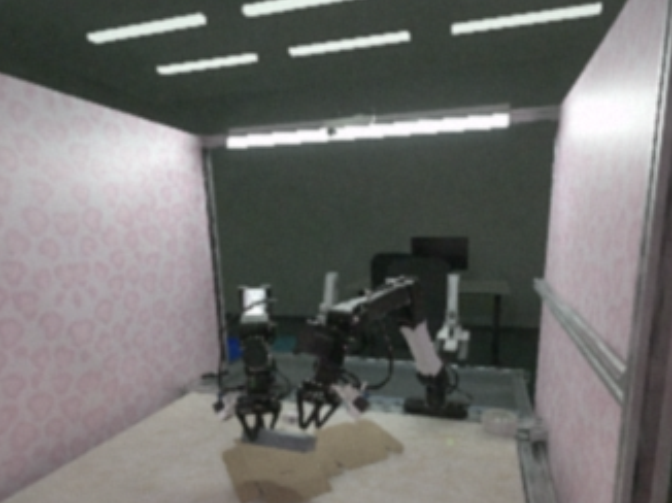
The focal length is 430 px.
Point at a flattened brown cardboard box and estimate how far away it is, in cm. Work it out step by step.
Position in the image: (264, 462)
Opposite edges: (229, 477), (404, 450)
Apparent span = √((404 − 229)² + (477 − 450)²) = 177 px
Real span ≈ 44.2 cm
Distance = focal length × real span / apparent span = 430 × 44.2 / 177 = 107.4 cm
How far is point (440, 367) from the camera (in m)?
1.29
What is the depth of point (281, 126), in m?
1.60
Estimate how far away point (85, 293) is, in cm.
121.0
